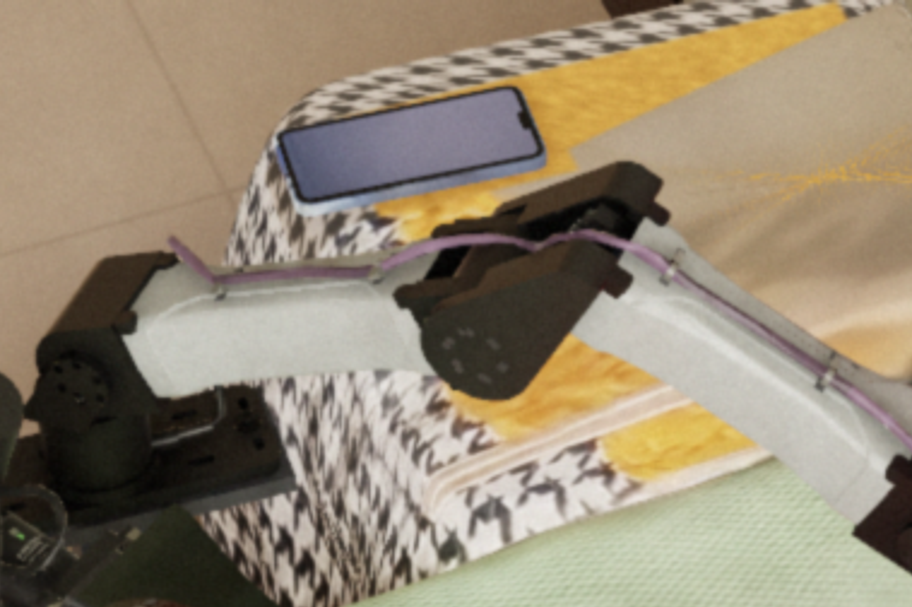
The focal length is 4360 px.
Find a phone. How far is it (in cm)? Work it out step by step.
Location: (482, 143)
Endpoints: (283, 175), (536, 125)
Apparent size = sqrt((536 - 283)^2 + (175 - 125)^2) = 258 px
True size: about 16.1 cm
Distance from the camera = focal length * true size / apparent size = 4360 * 16.1 / 258 = 272.1 cm
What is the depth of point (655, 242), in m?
2.207
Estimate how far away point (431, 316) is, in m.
2.231
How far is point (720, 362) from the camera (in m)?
2.198
